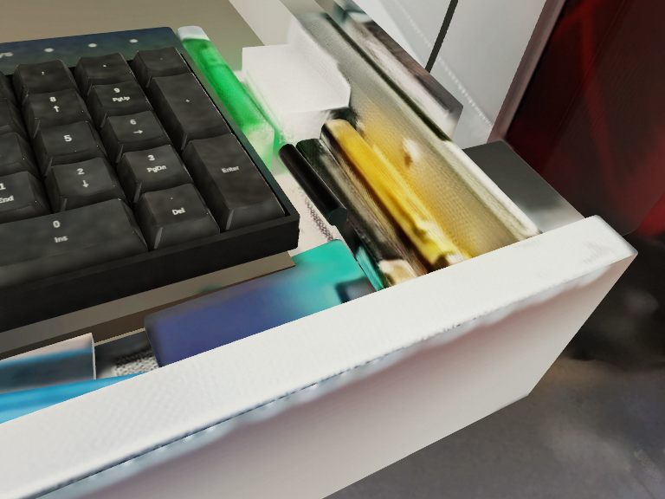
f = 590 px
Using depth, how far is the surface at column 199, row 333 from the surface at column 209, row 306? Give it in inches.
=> 0.4 inches
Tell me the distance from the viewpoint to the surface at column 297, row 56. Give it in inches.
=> 9.9 inches
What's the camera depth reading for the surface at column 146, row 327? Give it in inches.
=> 6.4 inches
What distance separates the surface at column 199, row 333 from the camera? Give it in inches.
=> 6.4 inches
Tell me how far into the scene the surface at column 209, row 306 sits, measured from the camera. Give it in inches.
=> 6.6 inches
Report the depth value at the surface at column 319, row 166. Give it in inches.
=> 8.3 inches
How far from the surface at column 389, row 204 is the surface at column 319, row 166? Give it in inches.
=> 1.2 inches
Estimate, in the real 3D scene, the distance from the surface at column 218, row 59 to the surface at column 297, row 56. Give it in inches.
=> 1.5 inches
